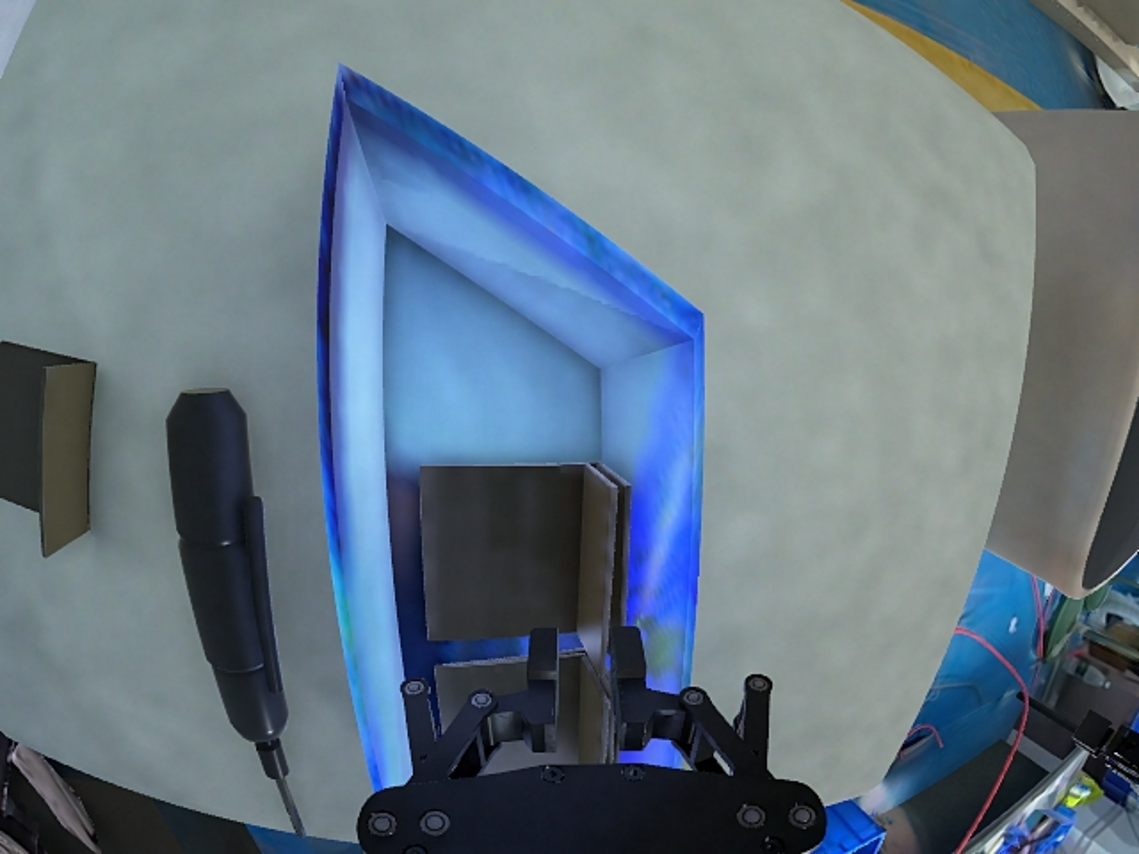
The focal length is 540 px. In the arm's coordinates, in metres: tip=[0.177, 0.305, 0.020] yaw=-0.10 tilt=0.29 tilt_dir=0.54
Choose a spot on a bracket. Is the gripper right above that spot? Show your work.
Bracket: at (534, 550)
Where the gripper would land: (535, 551)
Error right in the image: about 0.000 m
Error up in the image: about 0.000 m
Image right, in the arm's axes = (cos(yaw), sin(yaw)) = (cos(-0.10), sin(-0.10)) = (0.995, -0.100)
Image up, in the arm's axes = (-sin(yaw), cos(yaw)) = (0.100, 0.995)
Move = error right * image right + error up * image up = 0.000 * (0.995, -0.100) + 0.000 * (0.100, 0.995) = (0.000, 0.000) m
New position = tip + move = (0.177, 0.305) + (0.000, 0.000) = (0.177, 0.305) m
Length of the move = sqrt(0.000^2 + 0.000^2) = 0.000 m
Lined up (within 0.02 m)? 0.000 < 0.02, so yes
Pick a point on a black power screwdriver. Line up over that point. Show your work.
Black power screwdriver: at (209, 563)
Where the gripper would land: (535, 551)
Error right in the image: about -0.131 m
Error up in the image: about 0.010 m, ignoring height (the point only appears below the landing spot because of the viewpoint)
Image right, in the arm's axes = (cos(yaw), sin(yaw)) = (cos(-0.10), sin(-0.10)) = (0.995, -0.100)
Image up, in the arm's axes = (-sin(yaw), cos(yaw)) = (0.100, 0.995)
Move = error right * image right + error up * image up = -0.131 * (0.995, -0.100) + 0.010 * (0.100, 0.995) = (-0.129, 0.023) m
New position = tip + move = (0.177, 0.305) + (-0.129, 0.023) = (0.048, 0.328) m
Length of the move = sqrt((-0.129)^2 + 0.023^2) = 0.131 m
Already lined up (within 0.02 m)? 0.131 >= 0.02, so no
